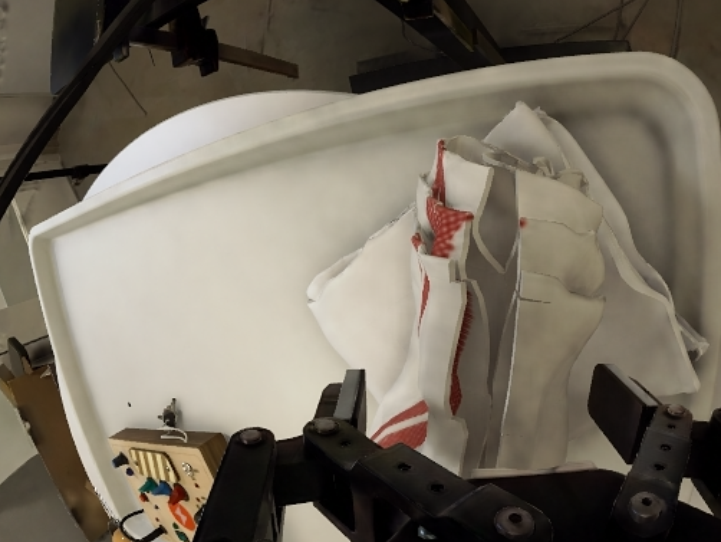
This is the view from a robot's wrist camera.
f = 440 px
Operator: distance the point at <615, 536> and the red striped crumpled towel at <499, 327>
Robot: 9.6 cm
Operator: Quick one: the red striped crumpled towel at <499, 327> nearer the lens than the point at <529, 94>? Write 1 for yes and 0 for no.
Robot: 1
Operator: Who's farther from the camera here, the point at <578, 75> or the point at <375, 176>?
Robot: the point at <375, 176>
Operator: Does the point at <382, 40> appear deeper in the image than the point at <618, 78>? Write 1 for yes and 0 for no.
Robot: 1
